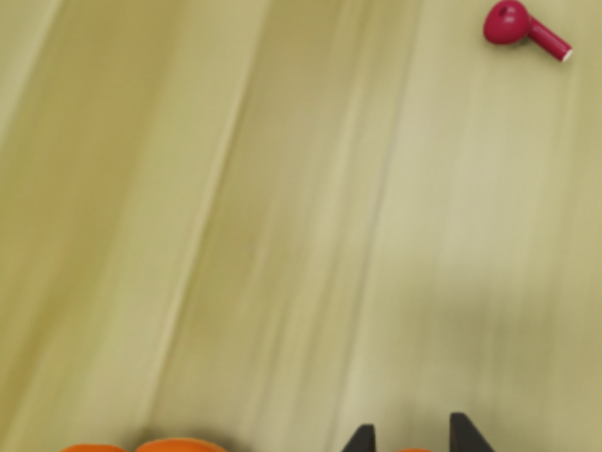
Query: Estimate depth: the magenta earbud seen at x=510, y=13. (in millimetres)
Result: Roughly 176 mm.
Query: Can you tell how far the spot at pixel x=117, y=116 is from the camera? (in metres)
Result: Roughly 0.206 m.
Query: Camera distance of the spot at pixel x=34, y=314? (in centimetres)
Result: Roughly 18.4 cm.
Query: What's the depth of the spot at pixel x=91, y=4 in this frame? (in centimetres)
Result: Roughly 22.7 cm.
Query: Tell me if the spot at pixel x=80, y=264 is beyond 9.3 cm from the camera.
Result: Yep.
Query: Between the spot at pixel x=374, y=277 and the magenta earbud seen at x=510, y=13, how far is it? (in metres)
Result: Roughly 0.106 m.
